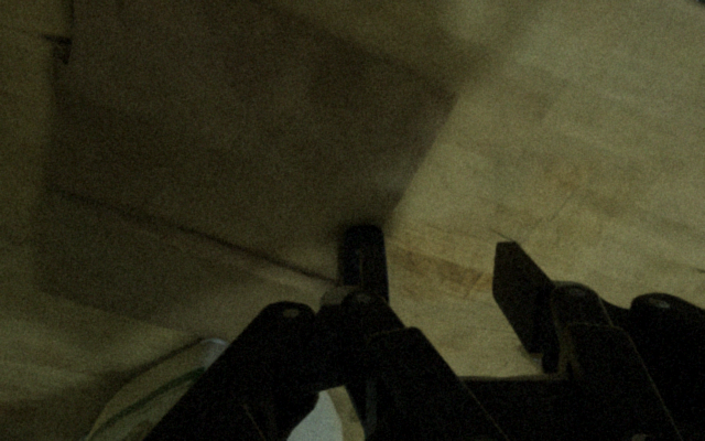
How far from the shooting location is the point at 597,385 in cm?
8.4

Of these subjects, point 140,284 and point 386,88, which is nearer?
point 386,88

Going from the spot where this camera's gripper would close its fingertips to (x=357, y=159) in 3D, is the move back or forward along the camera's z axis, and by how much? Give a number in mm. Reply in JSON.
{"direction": "forward", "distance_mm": 60}

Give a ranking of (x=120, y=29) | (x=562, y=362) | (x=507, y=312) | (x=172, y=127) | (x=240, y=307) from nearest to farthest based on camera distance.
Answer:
1. (x=562, y=362)
2. (x=507, y=312)
3. (x=120, y=29)
4. (x=172, y=127)
5. (x=240, y=307)

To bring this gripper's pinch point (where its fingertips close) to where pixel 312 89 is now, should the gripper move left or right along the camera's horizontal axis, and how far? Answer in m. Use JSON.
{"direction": "left", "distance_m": 0.048}

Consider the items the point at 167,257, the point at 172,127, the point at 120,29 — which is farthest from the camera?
the point at 167,257

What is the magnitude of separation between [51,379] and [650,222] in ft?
1.329

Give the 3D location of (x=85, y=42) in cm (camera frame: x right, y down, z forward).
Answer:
(-11.0, -7.3, 19.6)

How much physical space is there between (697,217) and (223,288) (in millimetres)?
270

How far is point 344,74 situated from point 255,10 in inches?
1.73

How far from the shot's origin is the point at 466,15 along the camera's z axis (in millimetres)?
195

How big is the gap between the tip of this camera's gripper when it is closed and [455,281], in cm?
12.2

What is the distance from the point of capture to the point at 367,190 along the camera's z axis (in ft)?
0.797

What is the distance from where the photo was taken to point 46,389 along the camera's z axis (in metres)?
0.350

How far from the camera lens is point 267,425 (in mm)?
101

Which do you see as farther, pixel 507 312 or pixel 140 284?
pixel 140 284

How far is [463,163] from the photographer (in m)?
0.238

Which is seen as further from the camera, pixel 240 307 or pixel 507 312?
pixel 240 307

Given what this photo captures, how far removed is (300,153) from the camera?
0.755 ft

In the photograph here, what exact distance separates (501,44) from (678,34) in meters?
0.074

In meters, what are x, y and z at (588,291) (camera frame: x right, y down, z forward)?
(0.062, 0.019, 0.125)

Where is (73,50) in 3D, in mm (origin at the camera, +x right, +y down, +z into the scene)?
(-116, -71, 198)

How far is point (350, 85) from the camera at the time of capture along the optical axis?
0.209 m

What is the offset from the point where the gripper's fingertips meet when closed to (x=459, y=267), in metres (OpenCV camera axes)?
(0.033, 0.011, 0.108)

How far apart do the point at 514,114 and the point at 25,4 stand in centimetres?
21.2

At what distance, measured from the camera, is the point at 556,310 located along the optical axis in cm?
11.8

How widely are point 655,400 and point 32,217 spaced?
285mm
